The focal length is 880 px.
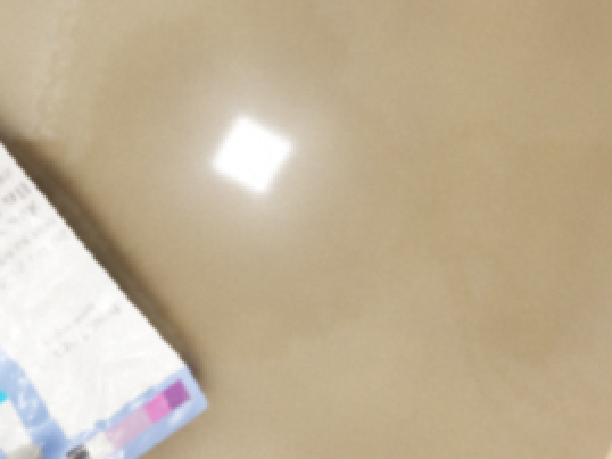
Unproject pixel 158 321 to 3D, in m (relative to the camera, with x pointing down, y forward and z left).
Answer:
(0.017, 0.158, 0.027)

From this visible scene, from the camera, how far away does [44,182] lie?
0.152 m

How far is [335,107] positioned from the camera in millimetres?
156

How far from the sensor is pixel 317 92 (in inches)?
6.11

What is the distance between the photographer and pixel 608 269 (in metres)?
0.167

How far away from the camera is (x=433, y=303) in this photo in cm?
16.4

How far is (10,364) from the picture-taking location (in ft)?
0.473

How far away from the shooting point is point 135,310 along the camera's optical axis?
0.150m

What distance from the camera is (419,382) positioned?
166mm

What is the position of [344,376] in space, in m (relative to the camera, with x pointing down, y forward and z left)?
(0.028, 0.164, -0.007)

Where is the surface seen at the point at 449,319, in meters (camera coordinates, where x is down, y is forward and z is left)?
(0.017, 0.165, -0.026)

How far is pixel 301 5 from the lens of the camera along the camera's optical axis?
0.153 metres
